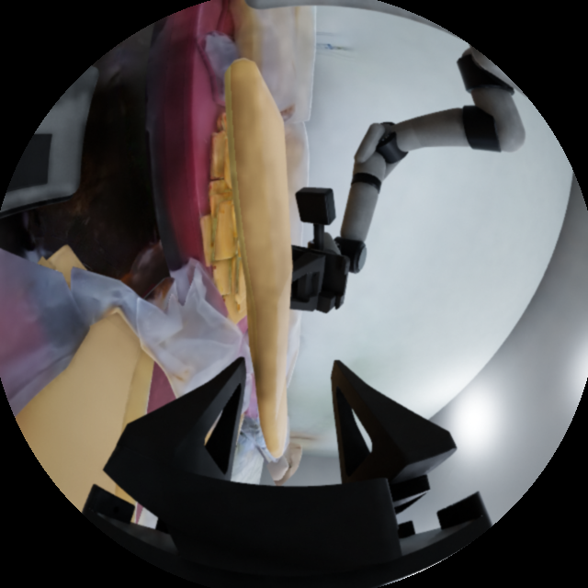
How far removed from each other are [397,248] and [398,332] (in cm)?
70.1

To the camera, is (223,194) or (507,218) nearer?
(223,194)

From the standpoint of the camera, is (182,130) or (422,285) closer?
(182,130)

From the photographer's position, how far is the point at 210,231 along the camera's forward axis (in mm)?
459

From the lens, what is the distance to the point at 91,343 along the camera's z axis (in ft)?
0.753

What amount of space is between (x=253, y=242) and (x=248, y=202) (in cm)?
1.4

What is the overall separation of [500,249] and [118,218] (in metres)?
2.235

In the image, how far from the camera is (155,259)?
1001 mm

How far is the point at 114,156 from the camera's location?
53.7 centimetres

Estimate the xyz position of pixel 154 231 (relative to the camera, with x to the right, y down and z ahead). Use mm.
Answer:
(-769, -348, 951)

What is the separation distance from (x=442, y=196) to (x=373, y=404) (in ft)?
4.182

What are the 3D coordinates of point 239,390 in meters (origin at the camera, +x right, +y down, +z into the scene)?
(-0.028, 0.050, 0.098)

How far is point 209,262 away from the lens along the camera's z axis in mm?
481

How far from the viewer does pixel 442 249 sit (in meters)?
1.050

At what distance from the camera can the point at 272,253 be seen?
7.8 cm

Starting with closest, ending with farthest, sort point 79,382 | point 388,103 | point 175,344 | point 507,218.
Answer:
point 79,382 → point 175,344 → point 388,103 → point 507,218

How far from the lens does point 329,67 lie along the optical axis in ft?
1.928

